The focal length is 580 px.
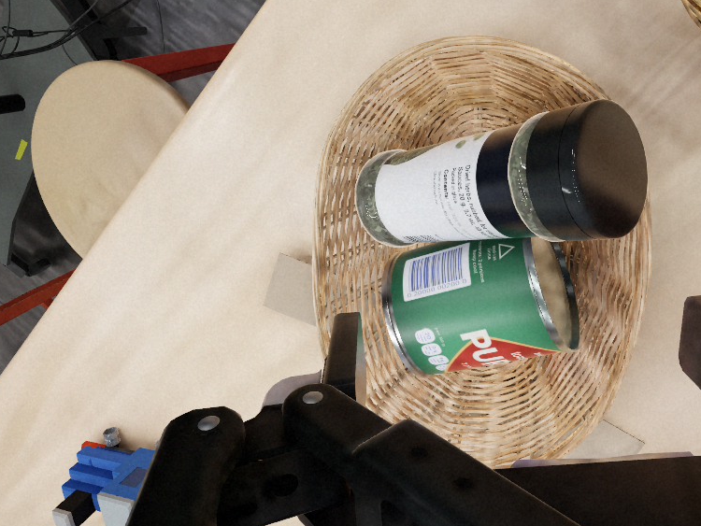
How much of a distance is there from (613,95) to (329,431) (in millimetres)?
234

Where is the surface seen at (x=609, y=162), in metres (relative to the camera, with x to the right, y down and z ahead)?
(0.090, -0.035, 0.195)

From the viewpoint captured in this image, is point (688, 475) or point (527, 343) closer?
point (688, 475)

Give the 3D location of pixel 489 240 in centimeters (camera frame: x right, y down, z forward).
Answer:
(6.3, -1.0, 26.0)

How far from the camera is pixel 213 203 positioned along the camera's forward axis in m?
0.387

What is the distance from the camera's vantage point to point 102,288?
461 millimetres

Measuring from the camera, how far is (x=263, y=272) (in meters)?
0.391

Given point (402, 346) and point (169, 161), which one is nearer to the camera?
point (402, 346)

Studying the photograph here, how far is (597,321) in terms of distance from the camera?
280 millimetres

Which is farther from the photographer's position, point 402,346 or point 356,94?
point 402,346

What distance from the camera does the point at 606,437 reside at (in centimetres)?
33.1

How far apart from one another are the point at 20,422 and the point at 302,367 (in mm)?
332

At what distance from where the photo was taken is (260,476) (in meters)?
0.107

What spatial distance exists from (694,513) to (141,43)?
68.69 inches

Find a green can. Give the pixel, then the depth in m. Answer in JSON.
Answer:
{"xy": [439, 292], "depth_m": 0.263}

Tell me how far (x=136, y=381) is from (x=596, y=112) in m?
0.415

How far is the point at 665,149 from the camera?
0.264m

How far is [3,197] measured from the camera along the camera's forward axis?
178.9 cm
